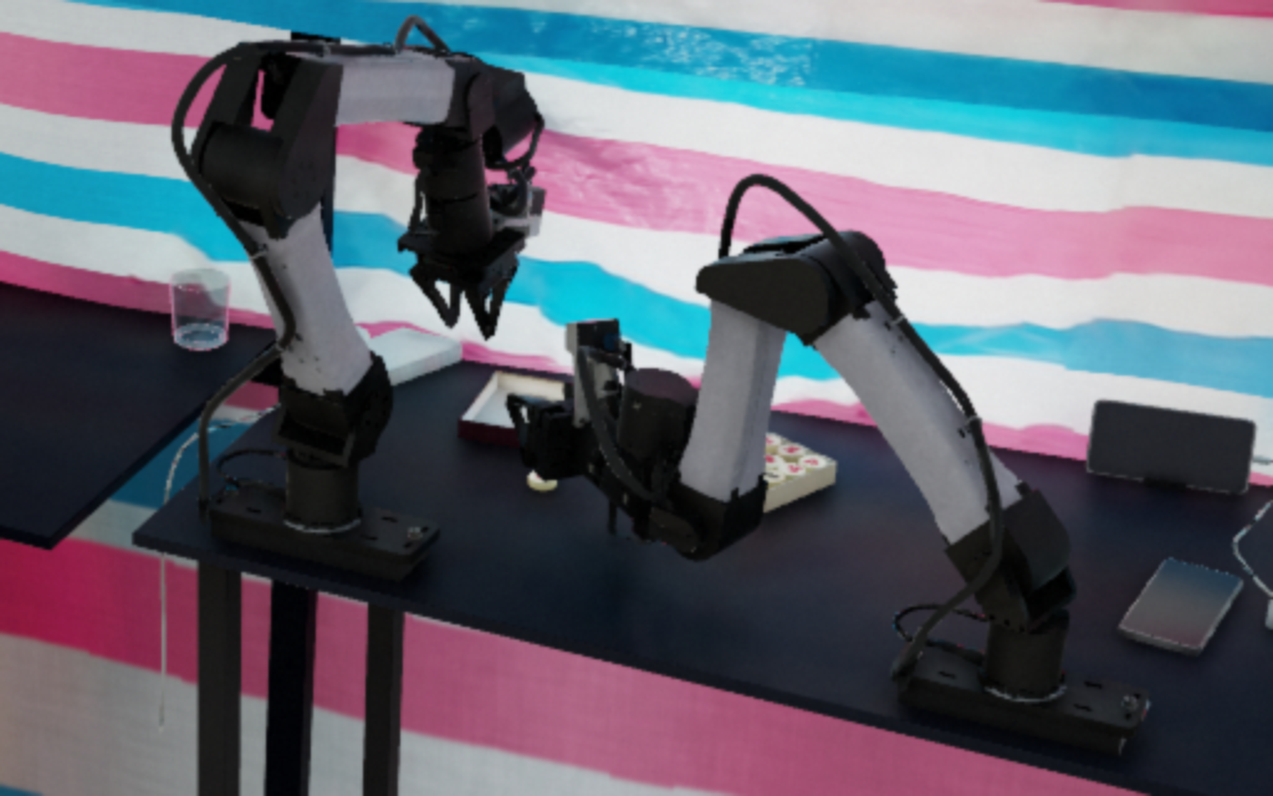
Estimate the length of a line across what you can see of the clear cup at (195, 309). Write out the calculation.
Real span: about 5.5 cm
Edge pixels: (172, 309), (228, 309)
Apparent span = 228 - 172 = 56 px
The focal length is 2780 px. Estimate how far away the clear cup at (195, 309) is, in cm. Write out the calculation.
Depth = focal length * real span / apparent span = 2780 * 5.5 / 56 = 273.0 cm
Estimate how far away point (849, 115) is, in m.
2.570
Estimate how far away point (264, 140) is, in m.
2.163
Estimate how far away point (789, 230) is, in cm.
262.4
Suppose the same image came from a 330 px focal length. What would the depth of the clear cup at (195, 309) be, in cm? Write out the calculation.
Depth = focal length * real span / apparent span = 330 * 5.5 / 56 = 32.4 cm
